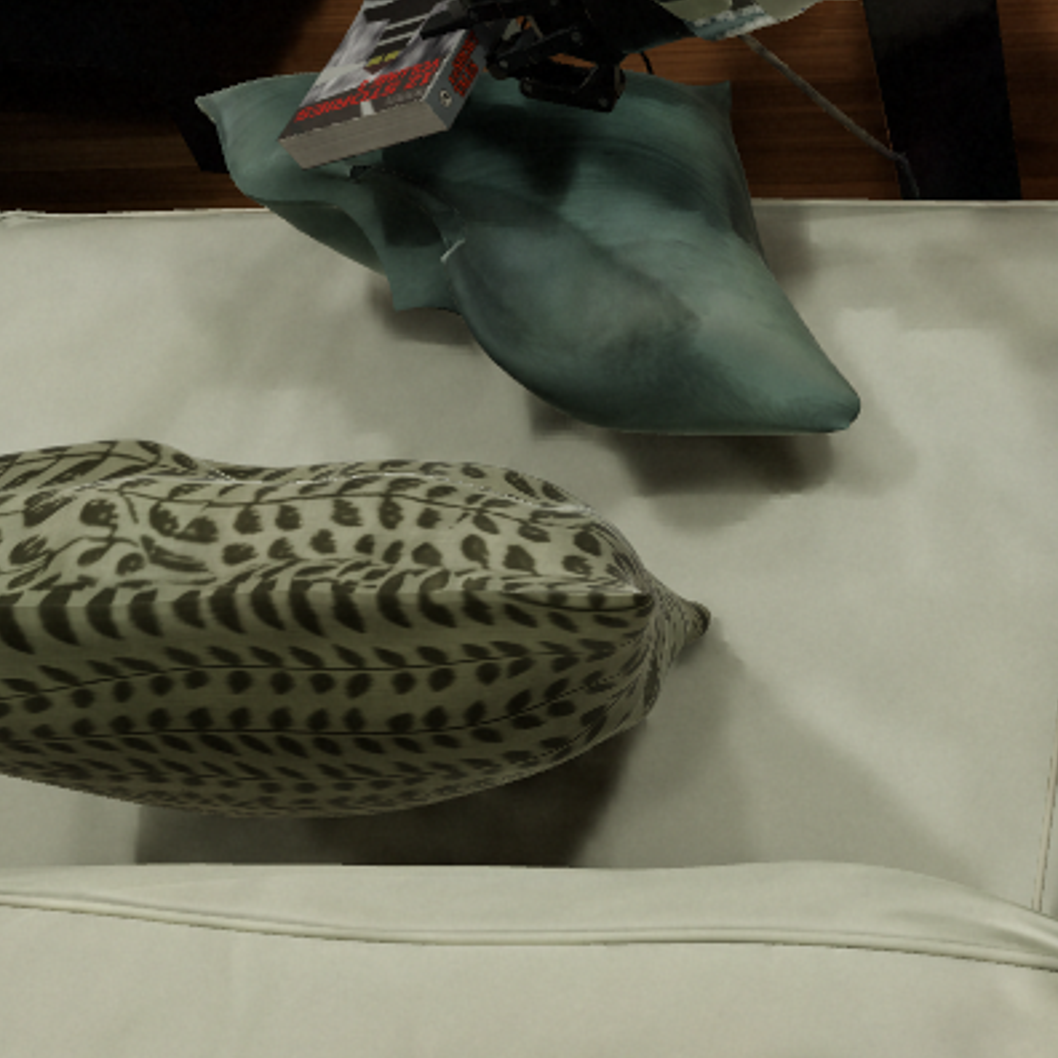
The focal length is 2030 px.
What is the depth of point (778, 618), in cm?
127.9
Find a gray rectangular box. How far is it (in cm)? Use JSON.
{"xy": [383, 108], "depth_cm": 115.9}
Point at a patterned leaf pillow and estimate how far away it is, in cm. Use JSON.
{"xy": [241, 666], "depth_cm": 88.4}
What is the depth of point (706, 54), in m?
2.380
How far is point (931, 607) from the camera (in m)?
1.269
